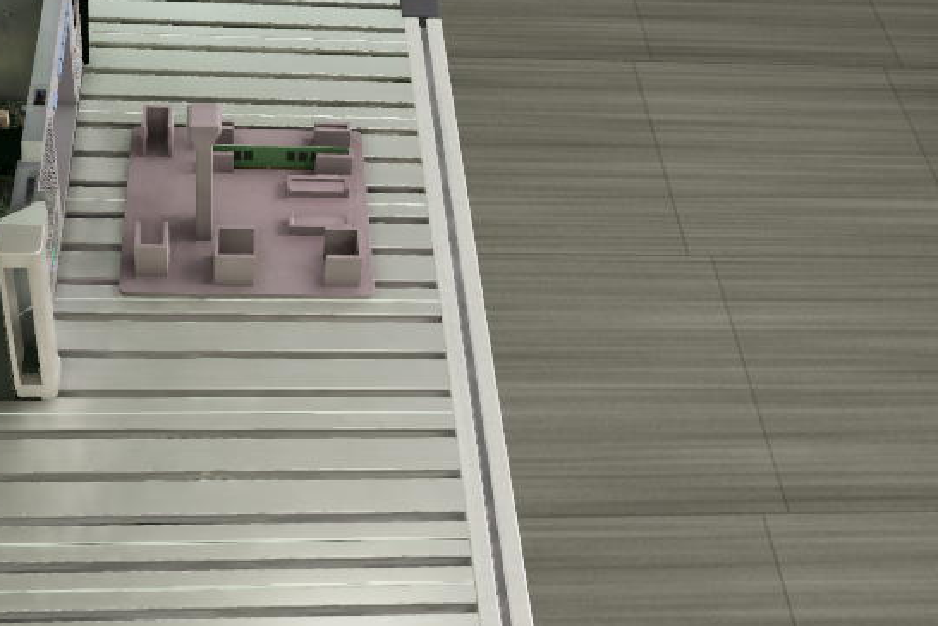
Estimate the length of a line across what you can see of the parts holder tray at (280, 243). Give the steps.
Physical size ≈ 21.9 cm
Edges: (125, 200), (367, 200)
Size in the image = 367 - 125 = 242 px
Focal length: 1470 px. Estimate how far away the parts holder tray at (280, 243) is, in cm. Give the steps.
Depth = focal length * physical size / size in the image = 1470 * 21.9 / 242 = 133.0 cm
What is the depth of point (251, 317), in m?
1.261
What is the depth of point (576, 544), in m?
2.041
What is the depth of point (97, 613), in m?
1.057
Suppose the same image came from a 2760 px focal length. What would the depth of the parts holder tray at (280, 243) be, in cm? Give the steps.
Depth = focal length * physical size / size in the image = 2760 * 21.9 / 242 = 249.8 cm
